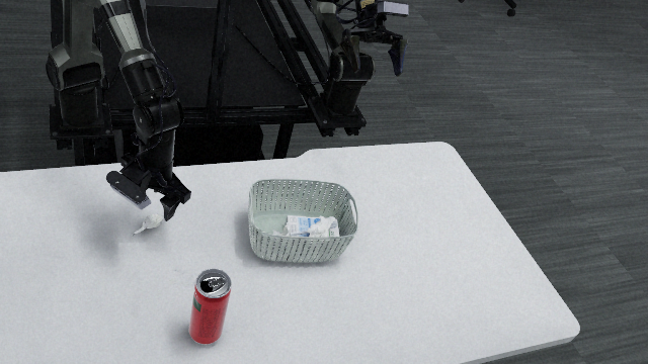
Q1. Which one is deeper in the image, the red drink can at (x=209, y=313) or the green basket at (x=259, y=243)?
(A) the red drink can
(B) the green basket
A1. (B)

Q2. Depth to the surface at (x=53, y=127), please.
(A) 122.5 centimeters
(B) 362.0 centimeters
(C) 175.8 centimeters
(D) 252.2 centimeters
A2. (A)

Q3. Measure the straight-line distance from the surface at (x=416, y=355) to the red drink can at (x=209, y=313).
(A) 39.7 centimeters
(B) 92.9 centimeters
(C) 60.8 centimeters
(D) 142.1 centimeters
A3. (A)

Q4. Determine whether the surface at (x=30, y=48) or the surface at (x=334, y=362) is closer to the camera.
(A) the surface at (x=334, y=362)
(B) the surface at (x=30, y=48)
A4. (A)

